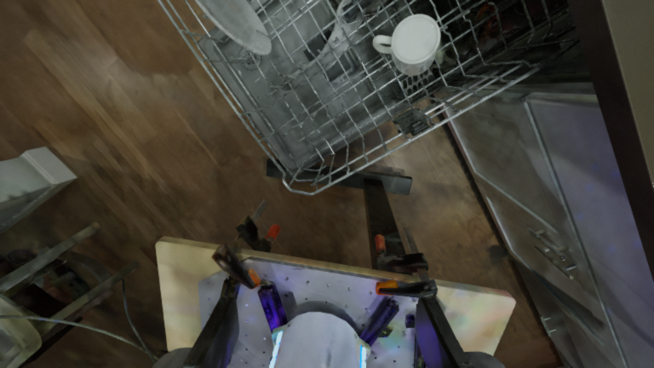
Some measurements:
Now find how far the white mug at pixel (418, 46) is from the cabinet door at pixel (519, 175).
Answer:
18.0 in.
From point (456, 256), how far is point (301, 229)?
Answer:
32.6 in.
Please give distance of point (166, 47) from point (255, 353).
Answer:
49.4 in.
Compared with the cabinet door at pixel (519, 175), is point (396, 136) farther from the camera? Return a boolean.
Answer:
False
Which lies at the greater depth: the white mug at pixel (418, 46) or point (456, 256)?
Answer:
Point (456, 256).
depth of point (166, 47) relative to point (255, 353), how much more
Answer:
23.1 in.
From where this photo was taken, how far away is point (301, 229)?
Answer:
56.0 in.
